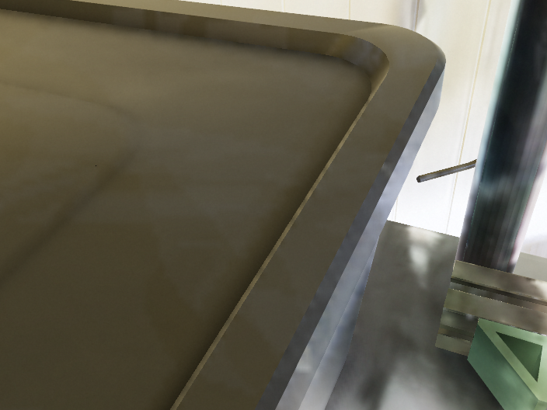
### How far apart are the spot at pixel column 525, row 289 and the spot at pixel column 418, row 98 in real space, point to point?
6.4 inches

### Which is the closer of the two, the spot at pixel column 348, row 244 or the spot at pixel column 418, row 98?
the spot at pixel column 348, row 244

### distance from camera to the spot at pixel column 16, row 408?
5.0 inches

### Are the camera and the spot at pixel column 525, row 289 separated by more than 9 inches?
yes

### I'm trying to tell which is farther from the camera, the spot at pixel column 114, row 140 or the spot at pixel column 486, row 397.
the spot at pixel column 486, row 397

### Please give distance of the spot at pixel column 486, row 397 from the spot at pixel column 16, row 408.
9.9 inches

